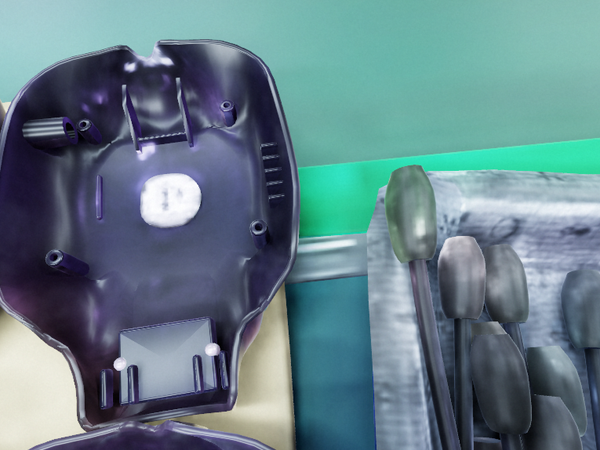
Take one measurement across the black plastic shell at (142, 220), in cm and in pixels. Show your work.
Real size: about 12.8 cm
Edge pixels: (116, 45), (172, 417)
Size in pixels = sqrt((172 - 116)^2 + (417 - 45)^2) = 376 px
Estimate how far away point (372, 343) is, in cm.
10.4
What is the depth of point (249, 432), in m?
0.12
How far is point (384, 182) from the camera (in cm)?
14.8
